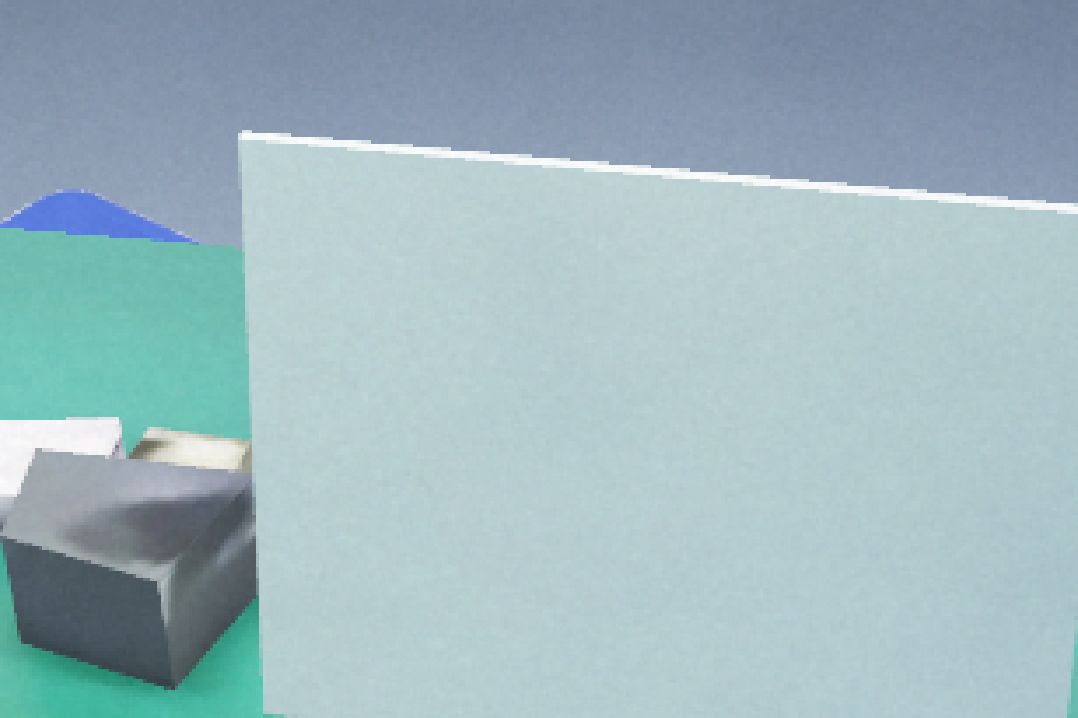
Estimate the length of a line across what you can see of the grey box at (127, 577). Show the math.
Physical span ≈ 11.5 cm
Endpoints: (117, 672), (141, 458)
Span in the image = √((141 − 117)² + (672 − 458)²) = 215 px
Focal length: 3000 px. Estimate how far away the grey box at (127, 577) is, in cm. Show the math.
Depth = focal length × physical span ÷ span in the image = 3000 × 11.5 ÷ 215 = 160.5 cm
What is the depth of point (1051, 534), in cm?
132.2
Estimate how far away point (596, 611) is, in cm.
144.3
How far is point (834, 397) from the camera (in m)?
1.307
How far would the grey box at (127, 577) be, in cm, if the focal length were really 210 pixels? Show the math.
Depth = focal length × physical span ÷ span in the image = 210 × 11.5 ÷ 215 = 11.2 cm
